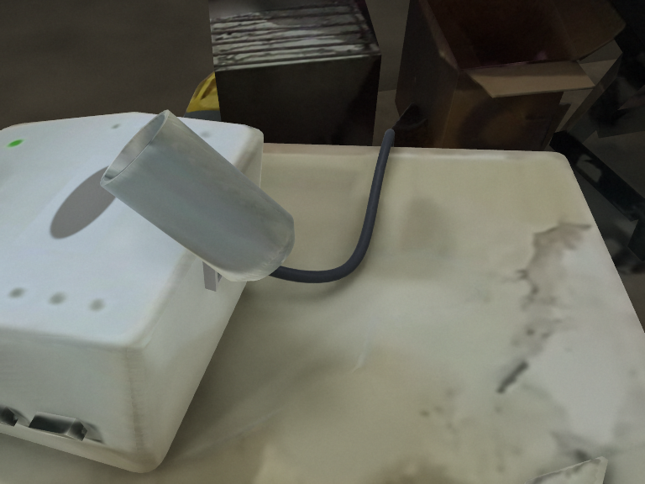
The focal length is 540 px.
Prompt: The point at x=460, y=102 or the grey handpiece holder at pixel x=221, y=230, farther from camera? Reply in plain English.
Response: The more distant is the point at x=460, y=102.

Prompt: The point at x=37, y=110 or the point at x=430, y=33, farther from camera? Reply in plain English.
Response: The more distant is the point at x=37, y=110.

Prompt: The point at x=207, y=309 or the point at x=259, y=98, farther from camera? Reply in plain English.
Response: The more distant is the point at x=259, y=98.

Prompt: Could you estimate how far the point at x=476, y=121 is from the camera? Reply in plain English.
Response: Somewhere near 1074 mm.

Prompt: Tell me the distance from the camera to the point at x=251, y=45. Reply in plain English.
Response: It's about 1005 mm away.

